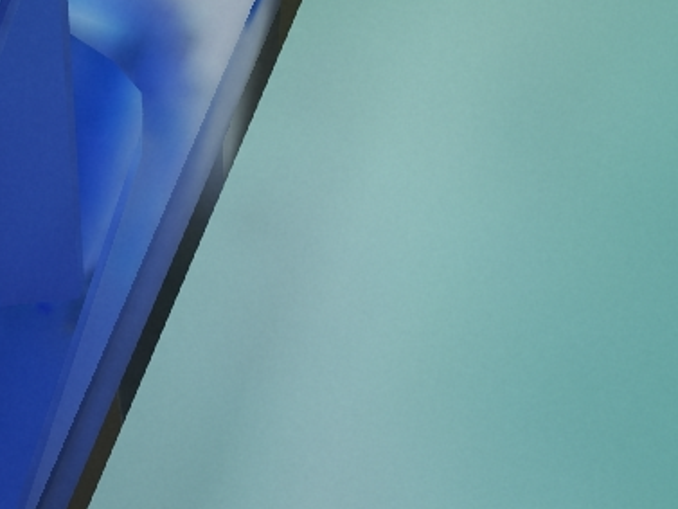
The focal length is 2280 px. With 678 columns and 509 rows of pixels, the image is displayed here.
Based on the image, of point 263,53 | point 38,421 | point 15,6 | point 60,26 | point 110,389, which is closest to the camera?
point 15,6

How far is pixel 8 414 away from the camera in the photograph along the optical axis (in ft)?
1.080

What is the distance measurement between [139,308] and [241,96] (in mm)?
46

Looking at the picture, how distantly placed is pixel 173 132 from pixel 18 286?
42mm

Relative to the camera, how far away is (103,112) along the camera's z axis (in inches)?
13.69

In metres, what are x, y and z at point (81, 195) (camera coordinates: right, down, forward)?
(-0.039, -0.009, 0.342)

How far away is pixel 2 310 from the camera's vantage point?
1.096 feet

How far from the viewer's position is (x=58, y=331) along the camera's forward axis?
0.335 meters

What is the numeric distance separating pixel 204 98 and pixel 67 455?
6.1cm

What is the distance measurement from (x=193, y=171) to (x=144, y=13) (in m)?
0.027

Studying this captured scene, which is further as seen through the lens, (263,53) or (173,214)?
(263,53)

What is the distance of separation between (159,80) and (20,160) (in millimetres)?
74

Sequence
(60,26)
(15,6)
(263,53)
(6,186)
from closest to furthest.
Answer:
(15,6) → (60,26) → (6,186) → (263,53)

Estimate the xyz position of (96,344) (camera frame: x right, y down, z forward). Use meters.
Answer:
(-0.037, 0.014, 0.343)

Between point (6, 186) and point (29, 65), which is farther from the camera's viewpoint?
point (6, 186)

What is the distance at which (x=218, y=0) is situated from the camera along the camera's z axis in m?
0.366

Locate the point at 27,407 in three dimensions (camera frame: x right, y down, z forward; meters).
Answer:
(-0.045, 0.022, 0.330)

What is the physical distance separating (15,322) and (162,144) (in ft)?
0.133

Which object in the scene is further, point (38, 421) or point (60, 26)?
point (38, 421)

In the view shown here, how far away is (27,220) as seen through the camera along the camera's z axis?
30.6 cm

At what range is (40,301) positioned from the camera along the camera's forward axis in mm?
335

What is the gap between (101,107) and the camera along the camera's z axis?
34.8cm

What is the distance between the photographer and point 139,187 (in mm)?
353
